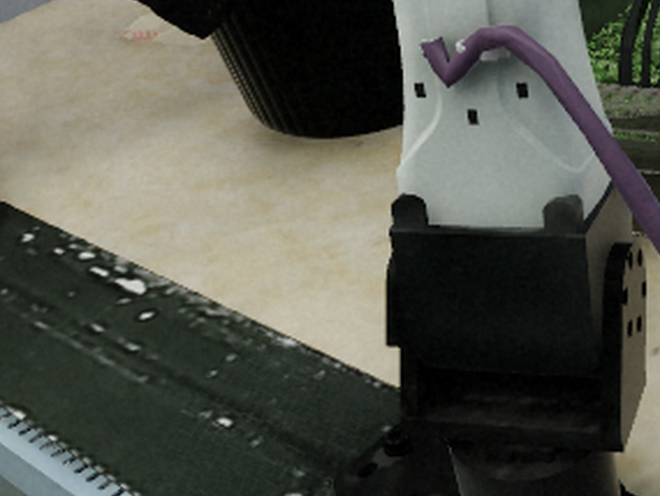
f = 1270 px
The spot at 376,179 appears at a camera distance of 31.9 inches.
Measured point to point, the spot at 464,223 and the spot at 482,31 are 2.7 inches apart.
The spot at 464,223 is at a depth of 16.1 inches.
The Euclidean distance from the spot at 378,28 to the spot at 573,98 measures 18.7 inches.
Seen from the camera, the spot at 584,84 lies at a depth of 16.0 inches.
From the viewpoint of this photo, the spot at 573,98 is 13.8 inches away.
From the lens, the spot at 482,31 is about 14.5 inches away.
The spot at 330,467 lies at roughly 23.0 inches from the camera.
